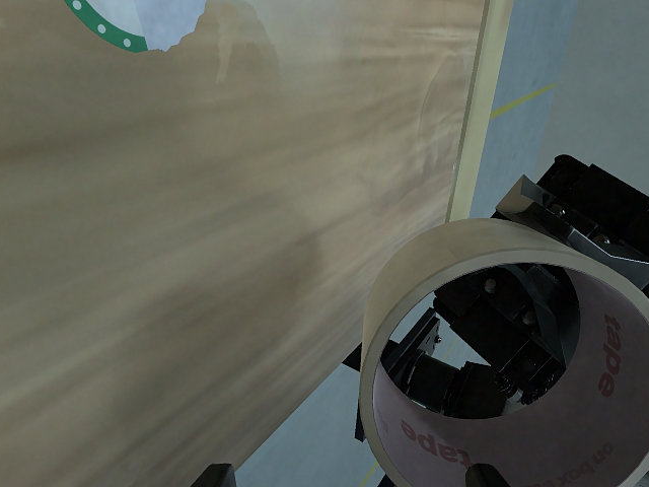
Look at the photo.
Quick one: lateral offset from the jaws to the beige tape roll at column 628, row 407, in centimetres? 8.1 right
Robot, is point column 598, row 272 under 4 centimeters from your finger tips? No.
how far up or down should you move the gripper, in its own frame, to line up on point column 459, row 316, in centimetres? 3.5 down
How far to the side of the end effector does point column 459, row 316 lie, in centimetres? 5.4 right
